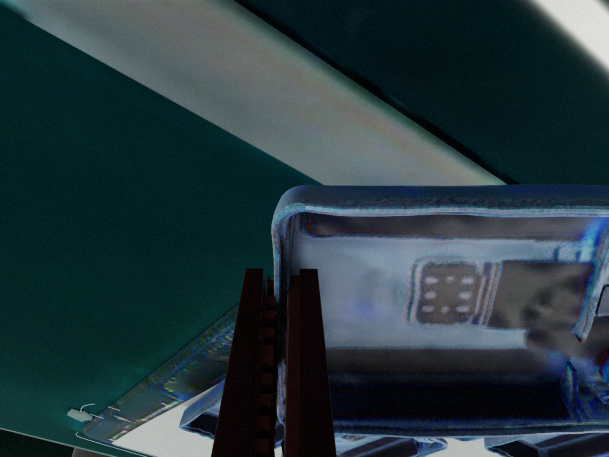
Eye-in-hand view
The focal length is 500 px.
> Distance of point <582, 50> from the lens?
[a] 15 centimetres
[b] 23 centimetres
a
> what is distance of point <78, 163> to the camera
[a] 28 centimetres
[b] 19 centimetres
b
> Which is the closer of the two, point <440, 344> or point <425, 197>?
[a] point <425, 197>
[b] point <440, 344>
a
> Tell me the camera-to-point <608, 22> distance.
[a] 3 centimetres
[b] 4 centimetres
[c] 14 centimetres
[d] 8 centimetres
c
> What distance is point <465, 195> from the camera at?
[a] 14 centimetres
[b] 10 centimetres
b
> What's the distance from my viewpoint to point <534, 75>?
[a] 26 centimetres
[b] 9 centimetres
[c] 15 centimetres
c
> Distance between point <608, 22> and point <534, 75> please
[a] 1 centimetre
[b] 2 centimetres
b
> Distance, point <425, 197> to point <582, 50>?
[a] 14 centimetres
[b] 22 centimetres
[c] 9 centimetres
c
